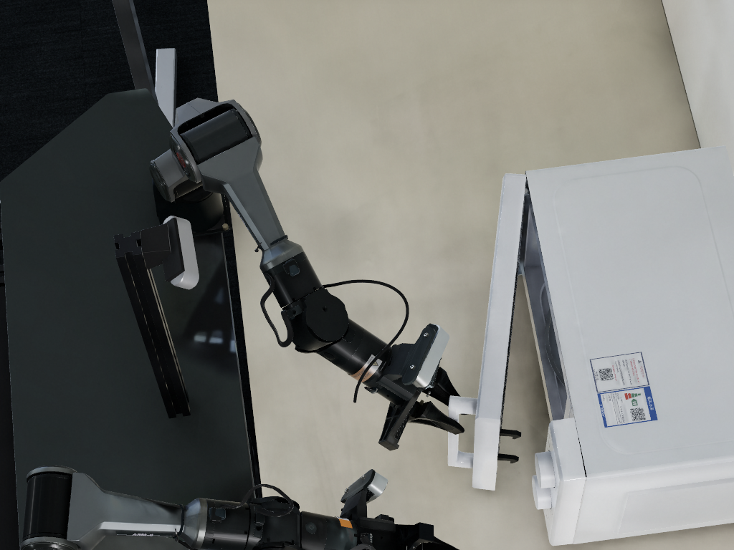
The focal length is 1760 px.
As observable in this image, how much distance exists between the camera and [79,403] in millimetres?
2411

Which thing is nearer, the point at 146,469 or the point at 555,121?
the point at 146,469

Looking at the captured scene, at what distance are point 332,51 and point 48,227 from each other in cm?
51.7

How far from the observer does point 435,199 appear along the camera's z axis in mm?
2575

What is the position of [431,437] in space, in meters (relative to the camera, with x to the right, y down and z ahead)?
(0.087, 0.222, 2.398)

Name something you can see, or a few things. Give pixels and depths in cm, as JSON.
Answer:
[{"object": "white microwave", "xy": [644, 339], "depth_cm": 217.2}]

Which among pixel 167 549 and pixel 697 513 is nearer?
pixel 167 549

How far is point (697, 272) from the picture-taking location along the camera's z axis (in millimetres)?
2212

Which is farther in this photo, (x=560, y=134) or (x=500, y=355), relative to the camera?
(x=560, y=134)

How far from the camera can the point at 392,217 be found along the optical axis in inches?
100.92

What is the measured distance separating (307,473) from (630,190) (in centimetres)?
57.4

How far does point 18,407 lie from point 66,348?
10.6cm

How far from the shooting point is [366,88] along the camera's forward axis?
8.764 feet

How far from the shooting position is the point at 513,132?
8.614ft

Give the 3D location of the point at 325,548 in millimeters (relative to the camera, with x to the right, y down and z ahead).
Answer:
(-47, 311, 2006)

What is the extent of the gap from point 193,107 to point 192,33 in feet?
4.953

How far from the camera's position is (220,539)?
6.456ft

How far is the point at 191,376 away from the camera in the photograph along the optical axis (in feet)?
7.955
